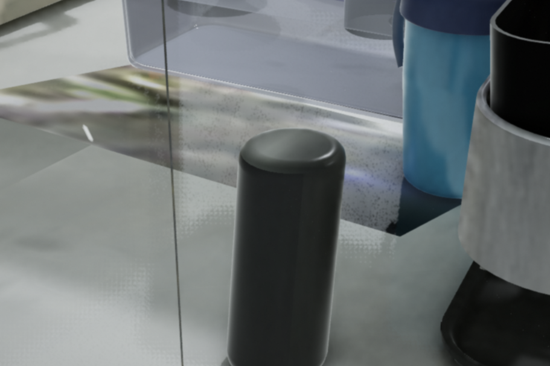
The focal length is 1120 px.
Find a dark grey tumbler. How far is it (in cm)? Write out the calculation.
Position in the image: (273, 292)
Edge pixels: (232, 251), (336, 260)
Size in the image = √((336 - 232)² + (260 - 251)²) = 104 px
True size ≈ 4.6 cm
Distance = focal length × true size / size in the image = 1120 × 4.6 / 104 = 49.5 cm
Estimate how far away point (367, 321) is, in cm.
56.4
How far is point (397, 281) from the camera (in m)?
0.598
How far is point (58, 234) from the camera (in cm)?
64.3
